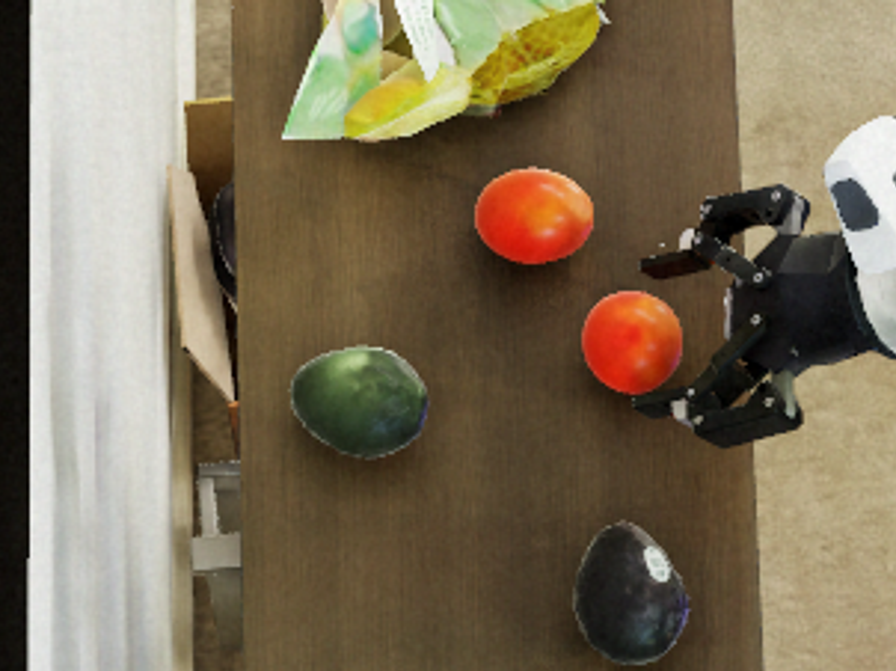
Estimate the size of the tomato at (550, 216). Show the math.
Physical size ≈ 6.8 cm
Opposite edges: (474, 216), (592, 216)
Size in the image = 592 - 474 = 118 px
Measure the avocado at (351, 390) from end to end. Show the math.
Physical size ≈ 7.1 cm
Opposite edges: (317, 356), (406, 445)
Size in the image = sqrt((406 - 317)^2 + (445 - 356)^2) = 126 px
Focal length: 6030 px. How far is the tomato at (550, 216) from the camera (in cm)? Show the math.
Depth = focal length * physical size / size in the image = 6030 * 6.8 / 118 = 347.5 cm
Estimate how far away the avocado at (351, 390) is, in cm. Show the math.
Depth = focal length * physical size / size in the image = 6030 * 7.1 / 126 = 339.8 cm
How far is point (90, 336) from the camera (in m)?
3.927
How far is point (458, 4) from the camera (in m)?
3.485
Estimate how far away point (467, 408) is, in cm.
347.4
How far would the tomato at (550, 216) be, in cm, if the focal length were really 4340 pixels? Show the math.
Depth = focal length * physical size / size in the image = 4340 * 6.8 / 118 = 250.1 cm
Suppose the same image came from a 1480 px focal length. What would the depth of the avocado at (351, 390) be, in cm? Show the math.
Depth = focal length * physical size / size in the image = 1480 * 7.1 / 126 = 83.4 cm
